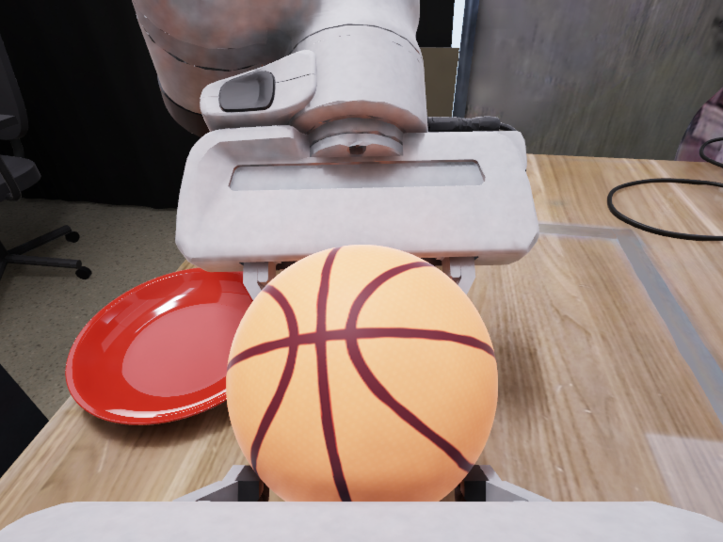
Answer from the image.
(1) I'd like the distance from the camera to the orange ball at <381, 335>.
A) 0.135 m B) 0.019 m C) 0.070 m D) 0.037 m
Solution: A) 0.135 m
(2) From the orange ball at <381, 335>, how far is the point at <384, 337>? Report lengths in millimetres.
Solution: 1 mm
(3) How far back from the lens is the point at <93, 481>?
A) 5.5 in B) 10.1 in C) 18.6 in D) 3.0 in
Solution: B) 10.1 in
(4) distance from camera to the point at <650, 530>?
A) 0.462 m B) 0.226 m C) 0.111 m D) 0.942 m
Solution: C) 0.111 m
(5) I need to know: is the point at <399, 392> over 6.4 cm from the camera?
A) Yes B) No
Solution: A) Yes
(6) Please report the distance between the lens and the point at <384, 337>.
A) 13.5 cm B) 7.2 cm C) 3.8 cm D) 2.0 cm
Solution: A) 13.5 cm
